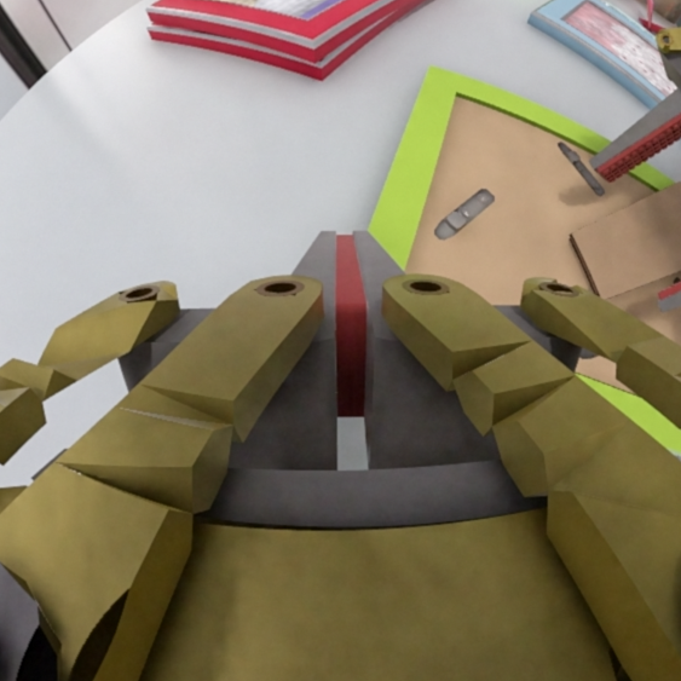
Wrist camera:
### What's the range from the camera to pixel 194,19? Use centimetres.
16.6 centimetres

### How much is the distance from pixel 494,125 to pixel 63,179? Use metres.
0.256 metres

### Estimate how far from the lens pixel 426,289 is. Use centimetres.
4.6 centimetres

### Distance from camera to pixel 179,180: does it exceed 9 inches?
no

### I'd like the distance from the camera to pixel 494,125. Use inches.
6.2 inches

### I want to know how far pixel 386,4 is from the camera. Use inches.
6.4 inches

